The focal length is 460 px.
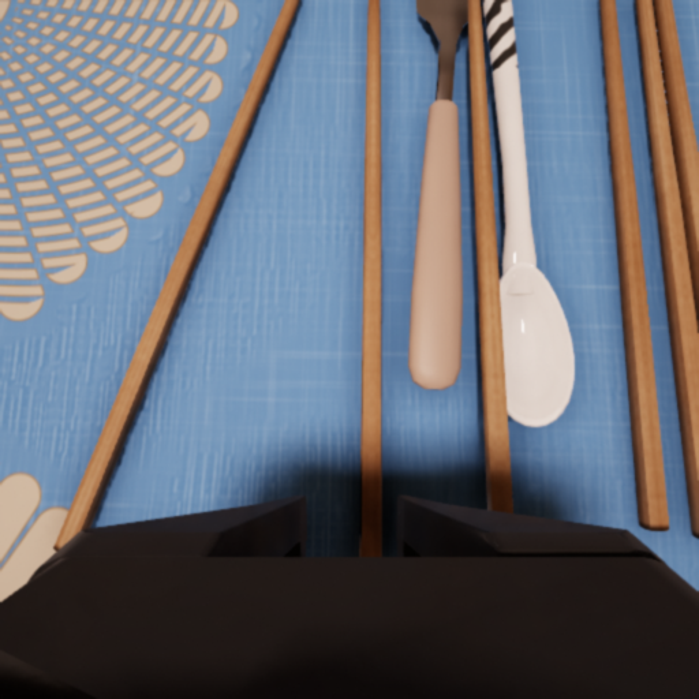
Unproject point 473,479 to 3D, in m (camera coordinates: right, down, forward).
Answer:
(0.039, 0.041, 0.145)

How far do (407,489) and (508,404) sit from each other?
0.04m

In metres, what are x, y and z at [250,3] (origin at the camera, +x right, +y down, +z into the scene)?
(-0.037, -0.131, 0.173)

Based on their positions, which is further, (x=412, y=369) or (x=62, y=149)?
(x=62, y=149)

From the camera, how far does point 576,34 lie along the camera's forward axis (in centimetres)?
17.1

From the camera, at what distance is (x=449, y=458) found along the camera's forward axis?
0.15 m

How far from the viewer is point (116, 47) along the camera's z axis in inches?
6.71

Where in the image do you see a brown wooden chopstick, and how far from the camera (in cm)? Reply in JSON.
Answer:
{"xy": [369, 294], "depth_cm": 14.8}

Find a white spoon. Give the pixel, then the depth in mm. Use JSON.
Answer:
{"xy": [533, 333], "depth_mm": 148}

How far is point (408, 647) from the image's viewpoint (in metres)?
0.04

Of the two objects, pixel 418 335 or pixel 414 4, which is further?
pixel 414 4

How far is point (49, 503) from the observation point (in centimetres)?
14.4

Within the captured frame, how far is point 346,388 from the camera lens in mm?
150

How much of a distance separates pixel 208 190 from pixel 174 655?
14.4 cm

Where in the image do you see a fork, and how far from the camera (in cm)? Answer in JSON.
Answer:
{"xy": [437, 201], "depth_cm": 15.1}

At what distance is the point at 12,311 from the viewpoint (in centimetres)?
15.4

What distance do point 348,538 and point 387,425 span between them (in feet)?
0.12

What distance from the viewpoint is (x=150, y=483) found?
14.5 centimetres

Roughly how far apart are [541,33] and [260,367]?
16.1cm
